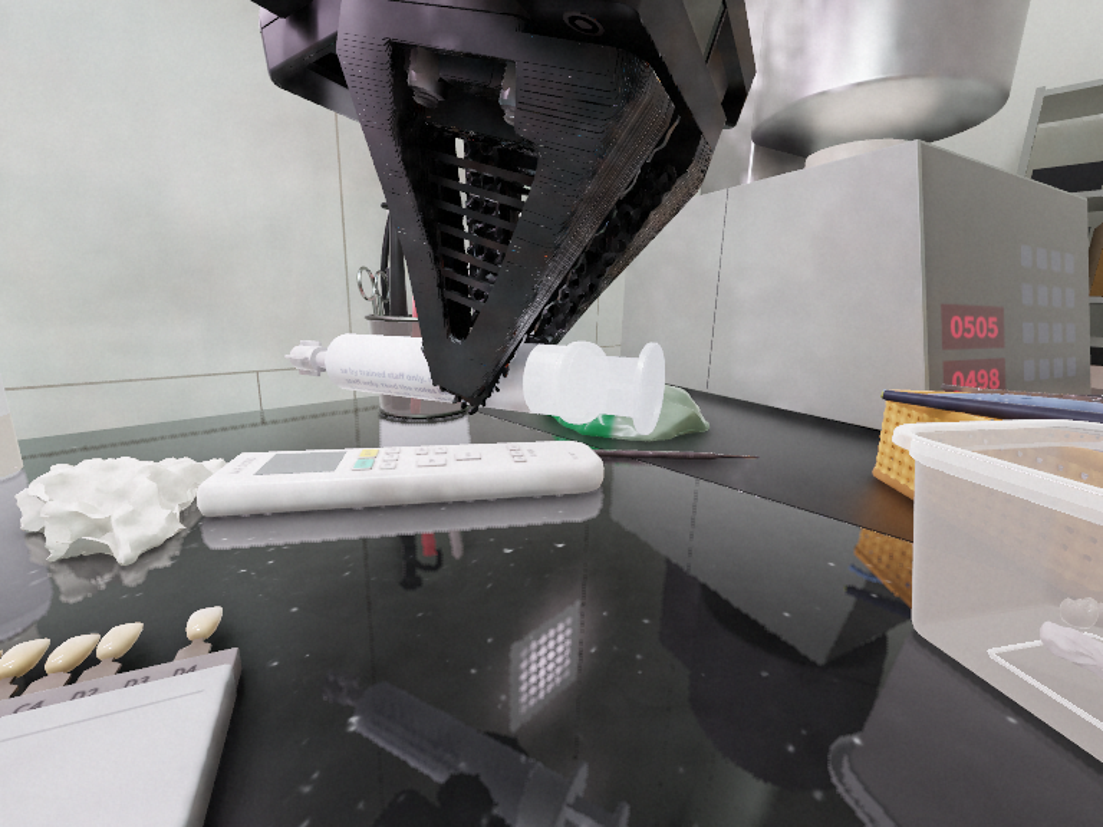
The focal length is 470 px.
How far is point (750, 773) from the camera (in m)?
0.091
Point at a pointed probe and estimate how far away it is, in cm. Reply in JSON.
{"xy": [608, 452], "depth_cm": 27.9}
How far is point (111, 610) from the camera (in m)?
0.133
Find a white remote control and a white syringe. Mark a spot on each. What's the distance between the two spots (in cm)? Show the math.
White remote control: pixel (359, 478), depth ~ 20.0 cm
White syringe: pixel (570, 396), depth ~ 10.8 cm
Gap in the image plane ~ 9.2 cm
Depth gap = 20.0 - 10.8 = 9.2 cm
Total distance = sqrt(gap in the image plane**2 + depth gap**2) = sqrt(9.2**2 + 9.2**2) = 13.0 cm
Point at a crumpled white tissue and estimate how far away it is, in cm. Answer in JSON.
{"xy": [128, 514], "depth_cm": 16.3}
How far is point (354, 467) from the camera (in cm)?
20.6
